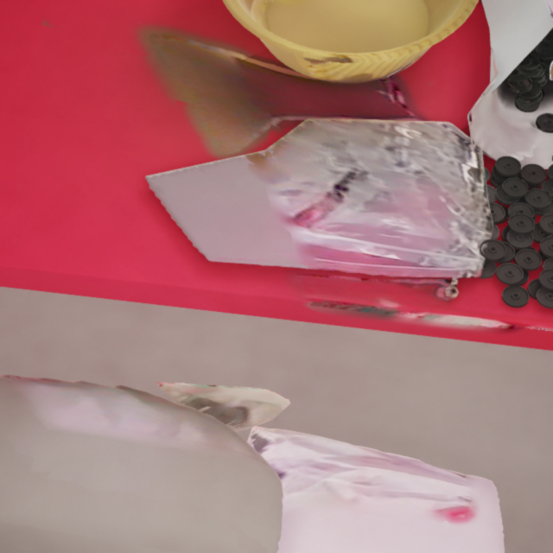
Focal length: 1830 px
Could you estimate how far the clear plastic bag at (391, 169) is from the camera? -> Around 8.0 ft.
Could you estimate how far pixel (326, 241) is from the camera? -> Around 7.7 ft.
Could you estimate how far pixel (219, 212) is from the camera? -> Around 7.8 ft.
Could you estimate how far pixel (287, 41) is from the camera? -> Around 8.1 ft.
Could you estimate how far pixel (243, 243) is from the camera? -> Around 7.7 ft.
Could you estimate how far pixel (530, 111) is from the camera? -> Around 8.3 ft.
